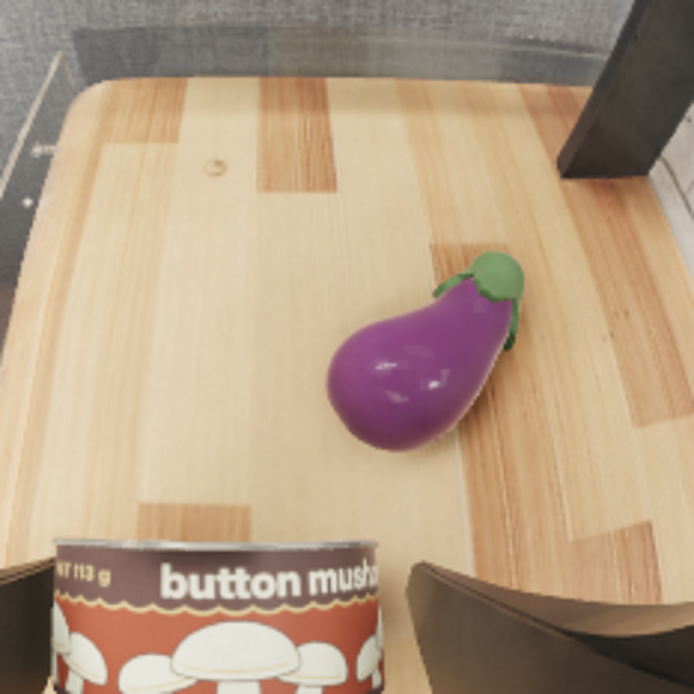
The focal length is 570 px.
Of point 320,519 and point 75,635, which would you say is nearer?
point 75,635

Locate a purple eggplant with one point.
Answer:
(388,382)

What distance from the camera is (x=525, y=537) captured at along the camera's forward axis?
0.157 m

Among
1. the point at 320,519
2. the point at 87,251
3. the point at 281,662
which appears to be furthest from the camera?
the point at 87,251

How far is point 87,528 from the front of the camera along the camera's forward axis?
0.468ft

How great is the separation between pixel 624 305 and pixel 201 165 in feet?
0.544

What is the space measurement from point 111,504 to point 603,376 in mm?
155

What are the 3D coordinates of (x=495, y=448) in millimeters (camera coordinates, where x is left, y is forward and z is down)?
(-44, 167, 32)

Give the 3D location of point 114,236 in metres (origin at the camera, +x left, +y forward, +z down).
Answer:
(0.080, 0.182, -0.036)

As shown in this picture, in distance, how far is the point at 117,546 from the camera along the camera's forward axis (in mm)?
85

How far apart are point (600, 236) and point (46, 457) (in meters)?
0.206

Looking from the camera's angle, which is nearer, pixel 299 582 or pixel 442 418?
pixel 299 582

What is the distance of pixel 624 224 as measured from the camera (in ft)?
0.688

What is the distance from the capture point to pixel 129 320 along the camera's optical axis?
17.0 cm

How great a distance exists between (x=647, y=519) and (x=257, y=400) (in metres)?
0.127

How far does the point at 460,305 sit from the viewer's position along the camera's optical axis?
171mm

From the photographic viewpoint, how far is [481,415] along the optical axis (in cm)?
17.1

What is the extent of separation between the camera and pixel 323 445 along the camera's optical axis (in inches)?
6.40
